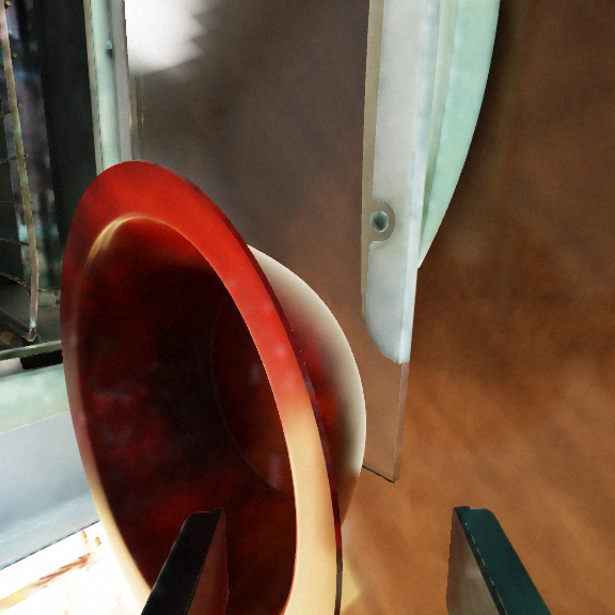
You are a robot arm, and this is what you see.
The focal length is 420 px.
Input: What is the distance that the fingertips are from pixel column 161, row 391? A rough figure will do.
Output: 5 in.
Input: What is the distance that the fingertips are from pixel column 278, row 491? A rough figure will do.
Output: 3 in.
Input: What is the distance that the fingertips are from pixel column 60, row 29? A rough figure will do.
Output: 12 in.
